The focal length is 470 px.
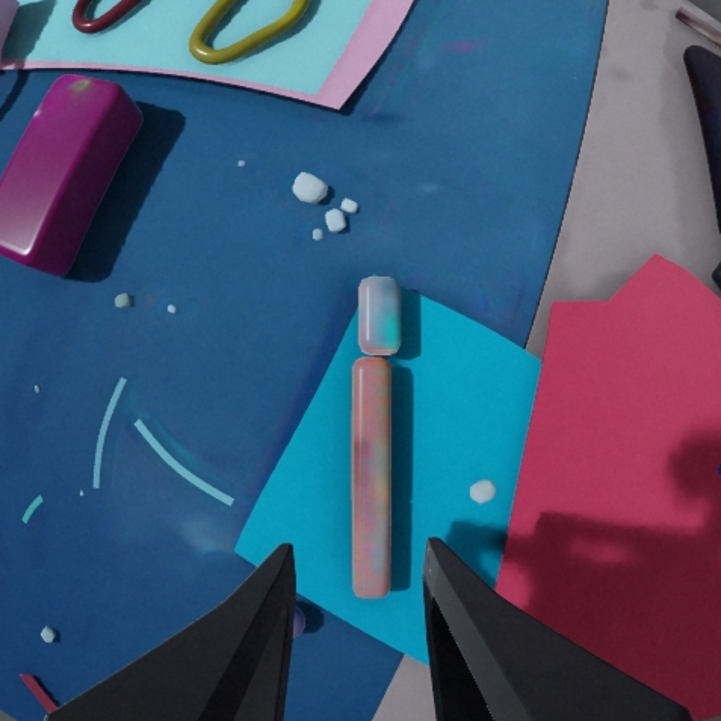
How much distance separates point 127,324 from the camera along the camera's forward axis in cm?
18.2

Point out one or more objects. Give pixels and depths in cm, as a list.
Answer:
- red paper [680, 546]: 17.2 cm
- pink marker [378, 414]: 16.4 cm
- magenta block [65, 130]: 15.6 cm

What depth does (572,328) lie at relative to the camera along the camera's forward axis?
17.8 centimetres

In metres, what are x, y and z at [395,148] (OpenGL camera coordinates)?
(0.014, 0.091, -0.188)

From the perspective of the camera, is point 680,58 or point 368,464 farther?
point 680,58

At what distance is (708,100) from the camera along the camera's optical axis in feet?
0.594

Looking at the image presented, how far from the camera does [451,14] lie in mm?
194

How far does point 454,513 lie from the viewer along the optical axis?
0.576 feet

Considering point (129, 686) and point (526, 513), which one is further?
point (526, 513)

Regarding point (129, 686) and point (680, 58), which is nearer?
point (129, 686)

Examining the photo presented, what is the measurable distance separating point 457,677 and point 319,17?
262mm

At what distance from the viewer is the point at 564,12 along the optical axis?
0.642ft

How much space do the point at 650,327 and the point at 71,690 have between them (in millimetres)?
337

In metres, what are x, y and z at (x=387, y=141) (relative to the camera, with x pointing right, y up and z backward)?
(0.011, 0.095, -0.188)

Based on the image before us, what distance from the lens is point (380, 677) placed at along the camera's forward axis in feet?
0.568

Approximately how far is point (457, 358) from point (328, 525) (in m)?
0.082

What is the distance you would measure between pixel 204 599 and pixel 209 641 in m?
0.138

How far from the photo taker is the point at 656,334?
0.179 metres
